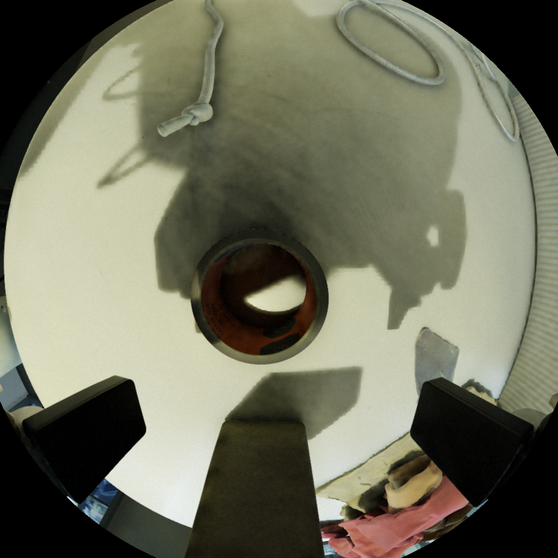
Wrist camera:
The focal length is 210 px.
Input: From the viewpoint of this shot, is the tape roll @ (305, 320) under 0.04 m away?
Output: No.
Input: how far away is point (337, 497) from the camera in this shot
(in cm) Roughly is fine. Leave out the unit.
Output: 12
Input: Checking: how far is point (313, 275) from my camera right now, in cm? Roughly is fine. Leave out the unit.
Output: 6
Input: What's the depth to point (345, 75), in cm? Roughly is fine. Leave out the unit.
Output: 7
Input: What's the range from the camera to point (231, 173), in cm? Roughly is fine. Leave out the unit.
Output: 8
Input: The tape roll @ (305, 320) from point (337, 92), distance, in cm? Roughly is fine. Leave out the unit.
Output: 12
